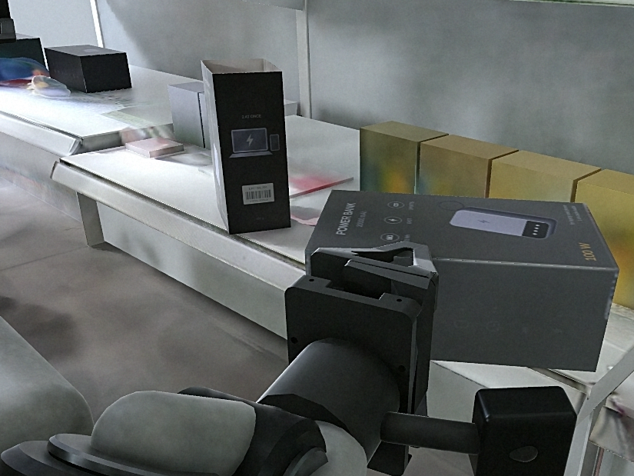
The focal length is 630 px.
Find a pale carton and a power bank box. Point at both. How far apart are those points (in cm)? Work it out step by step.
Pale carton: at (187, 94), depth ≈ 103.2 cm
Power bank box: at (253, 107), depth ≈ 67.3 cm
Difference across the image ≈ 22.6 cm
Depth difference = 103.2 − 67.3 = 35.9 cm
Total distance = √(difference across the image² + depth difference²) = √(22.6² + 35.9²) = 42.4 cm
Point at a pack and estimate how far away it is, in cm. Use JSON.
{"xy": [101, 68], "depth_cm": 132.2}
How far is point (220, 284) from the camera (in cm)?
87.3
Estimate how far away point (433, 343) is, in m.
0.387
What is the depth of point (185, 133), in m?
1.077
